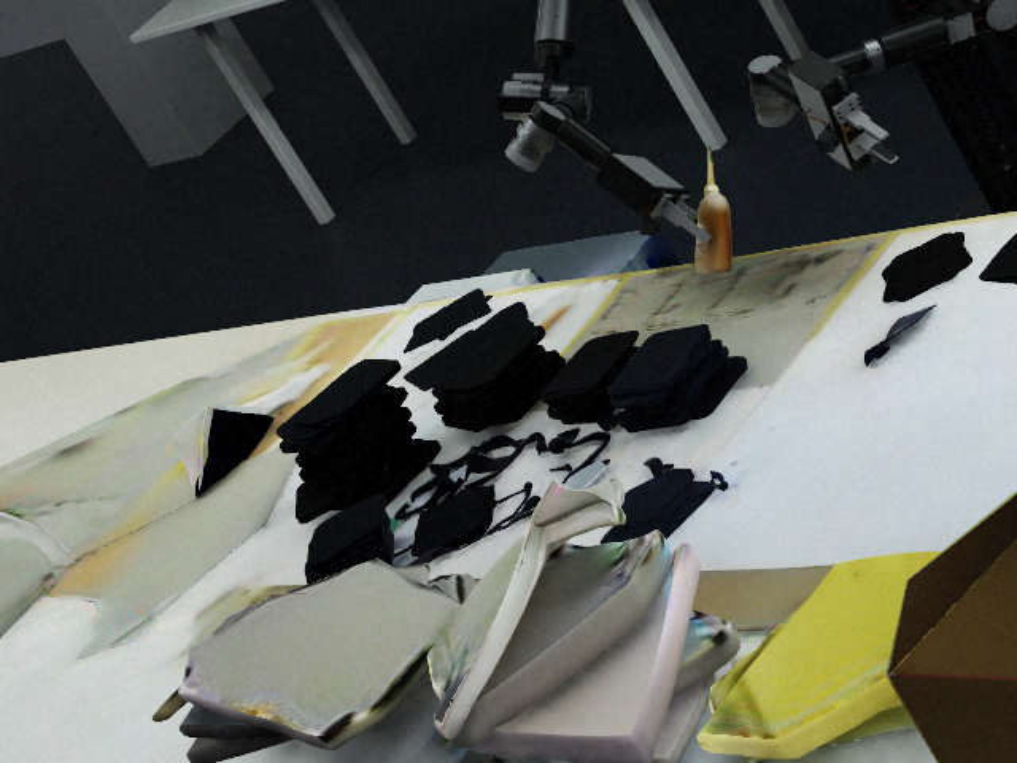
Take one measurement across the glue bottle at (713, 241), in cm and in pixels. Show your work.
Actual span ≈ 11.1 cm
Edges: (713, 192), (713, 273)
Span in pixels = 273 - 192 = 81 px
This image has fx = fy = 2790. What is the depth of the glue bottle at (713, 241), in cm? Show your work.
Distance from the camera = focal length * actual span / span in pixels = 2790 * 11.1 / 81 = 382.3 cm
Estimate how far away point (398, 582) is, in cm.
334.6
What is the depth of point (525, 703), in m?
3.057
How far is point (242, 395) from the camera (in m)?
4.652
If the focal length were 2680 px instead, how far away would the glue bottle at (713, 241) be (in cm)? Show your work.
Distance from the camera = focal length * actual span / span in pixels = 2680 * 11.1 / 81 = 367.3 cm
